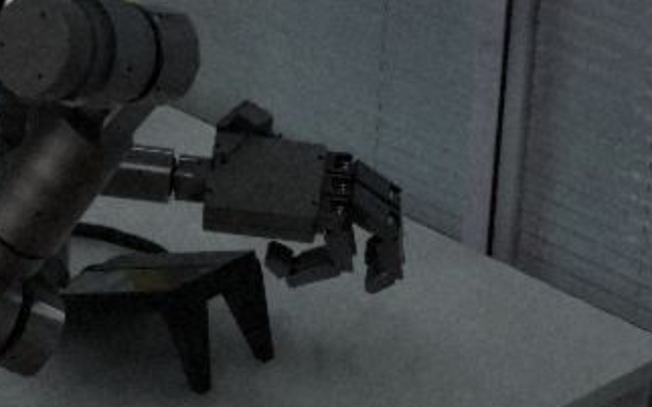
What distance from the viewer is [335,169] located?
13.085ft

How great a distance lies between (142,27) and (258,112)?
17.93 inches

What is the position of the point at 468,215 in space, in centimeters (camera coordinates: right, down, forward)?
(14.4, 1.2, 445.3)

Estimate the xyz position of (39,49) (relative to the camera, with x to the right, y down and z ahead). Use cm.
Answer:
(-22.9, -12.3, 352.4)

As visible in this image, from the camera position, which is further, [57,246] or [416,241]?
[416,241]

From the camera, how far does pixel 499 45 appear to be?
14.267 feet

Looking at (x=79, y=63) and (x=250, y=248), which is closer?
(x=79, y=63)

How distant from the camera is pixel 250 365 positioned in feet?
13.852

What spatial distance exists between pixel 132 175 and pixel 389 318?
0.448 metres

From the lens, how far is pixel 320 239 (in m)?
4.459

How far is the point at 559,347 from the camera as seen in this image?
429.0cm

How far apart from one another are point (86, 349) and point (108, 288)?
0.066 m

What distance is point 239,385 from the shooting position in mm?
4186

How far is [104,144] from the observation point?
11.976 ft

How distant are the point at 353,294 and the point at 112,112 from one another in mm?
771

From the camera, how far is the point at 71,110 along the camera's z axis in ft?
12.020

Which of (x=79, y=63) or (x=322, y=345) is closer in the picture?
(x=79, y=63)
